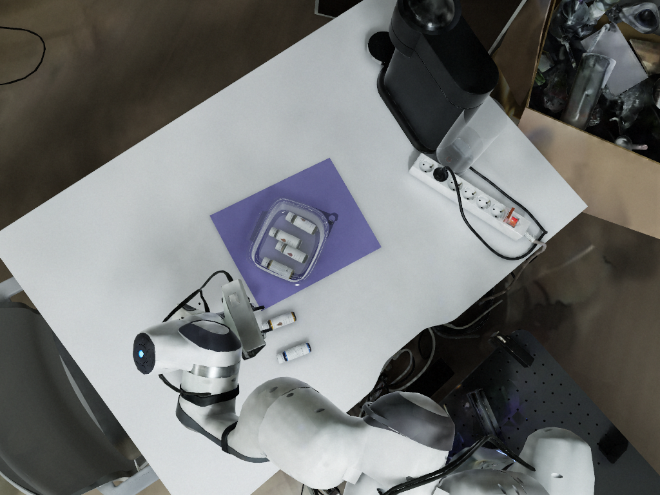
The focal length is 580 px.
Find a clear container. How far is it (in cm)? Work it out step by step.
Location: (293, 251)
Opposite edges: (270, 276), (304, 203)
Size in pixels = sqrt((304 - 270)^2 + (276 - 203)^2) = 81 px
Real size ≈ 18.8 cm
Distance from the camera = focal length * real size / size in pixels = 580 * 18.8 / 81 = 134.6 cm
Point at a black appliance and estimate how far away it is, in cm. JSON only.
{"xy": [434, 98], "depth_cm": 130.7}
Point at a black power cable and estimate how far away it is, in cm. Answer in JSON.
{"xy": [501, 256], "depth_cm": 142.6}
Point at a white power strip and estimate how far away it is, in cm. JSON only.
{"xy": [501, 222], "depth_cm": 141.6}
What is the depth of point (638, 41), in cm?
202.0
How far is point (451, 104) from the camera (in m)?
1.263
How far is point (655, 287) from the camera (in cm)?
227.9
